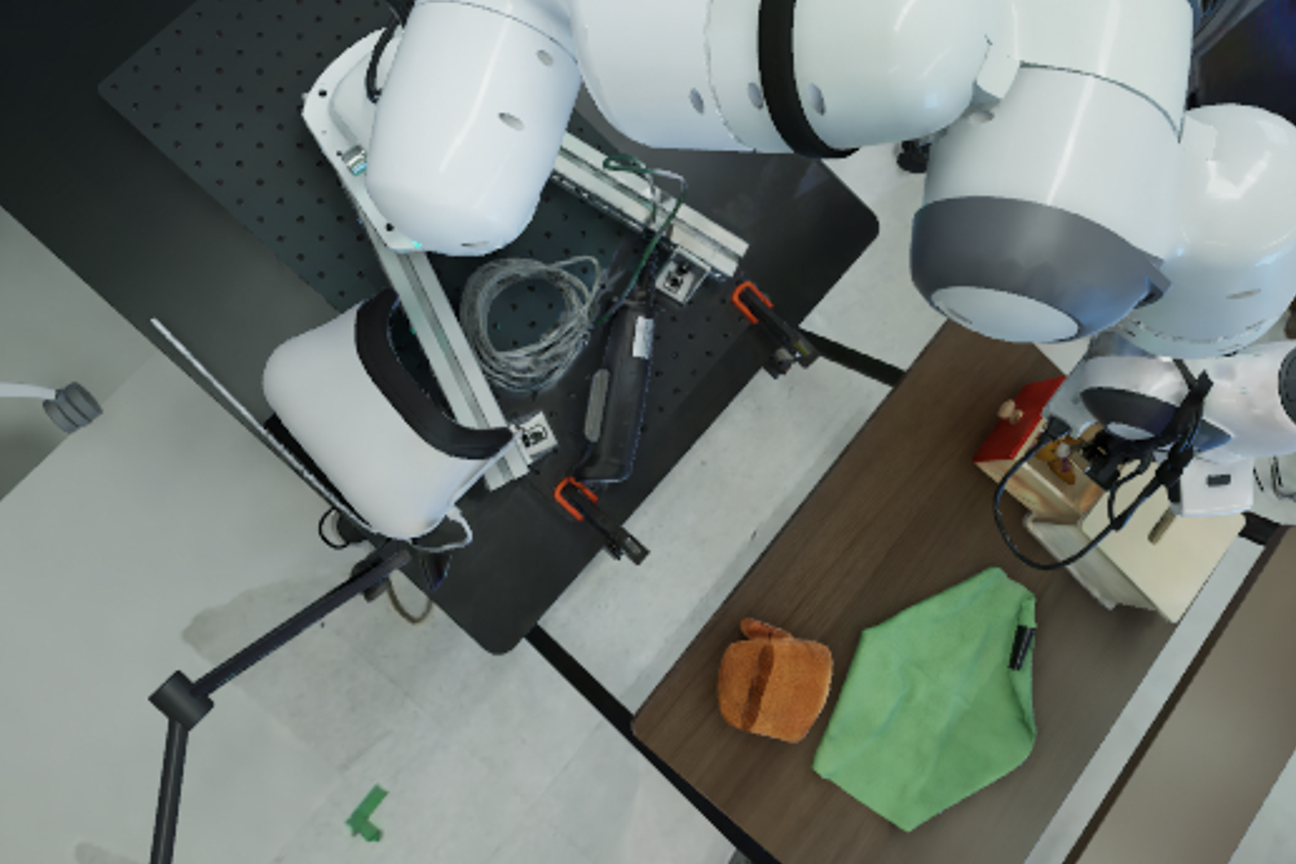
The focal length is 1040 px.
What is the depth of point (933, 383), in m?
1.189
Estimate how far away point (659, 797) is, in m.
1.758
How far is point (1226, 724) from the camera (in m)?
1.086
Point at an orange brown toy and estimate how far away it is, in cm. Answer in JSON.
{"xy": [762, 674], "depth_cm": 105.8}
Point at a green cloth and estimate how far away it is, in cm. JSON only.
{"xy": [955, 671], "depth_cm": 114.5}
